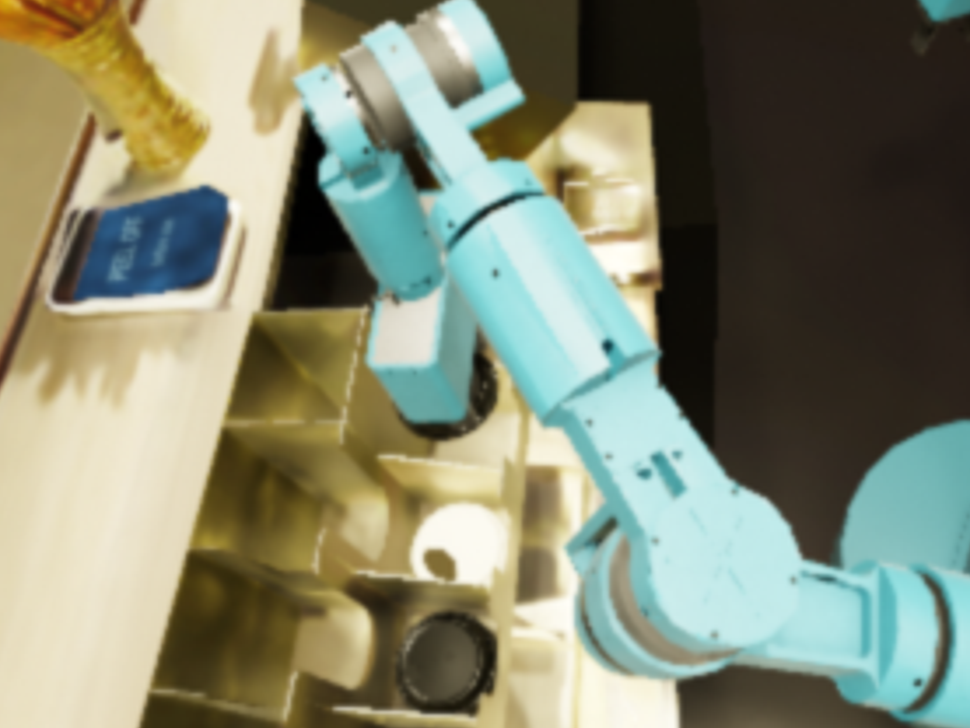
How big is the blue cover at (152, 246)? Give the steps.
Actual span ≈ 15.2 cm
Edge pixels: (84, 264), (223, 229)
Apparent span = √((223 - 84)² + (264 - 229)²) = 143 px
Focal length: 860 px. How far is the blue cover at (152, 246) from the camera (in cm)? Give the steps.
Depth = focal length · actual span / apparent span = 860 · 15.2 / 143 = 91.4 cm
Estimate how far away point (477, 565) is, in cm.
77.6
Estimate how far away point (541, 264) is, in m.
0.396
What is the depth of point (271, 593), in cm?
75.5
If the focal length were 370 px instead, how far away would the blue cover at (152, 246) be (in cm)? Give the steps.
Depth = focal length · actual span / apparent span = 370 · 15.2 / 143 = 39.3 cm
